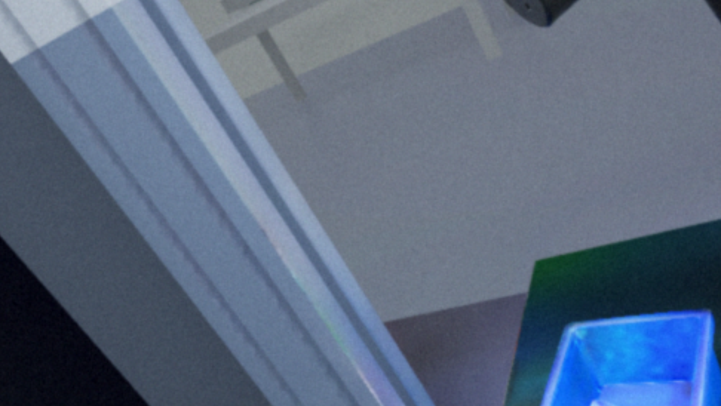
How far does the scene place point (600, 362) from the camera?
0.516 metres

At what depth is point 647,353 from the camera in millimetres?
492

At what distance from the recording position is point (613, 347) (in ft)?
1.648

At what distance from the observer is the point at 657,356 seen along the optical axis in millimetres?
489

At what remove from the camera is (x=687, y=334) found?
18.42 inches

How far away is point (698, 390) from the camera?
1.340 ft

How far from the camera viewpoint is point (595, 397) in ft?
1.689

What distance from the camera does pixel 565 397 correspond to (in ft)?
1.568

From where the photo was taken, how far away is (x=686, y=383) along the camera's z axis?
0.489m
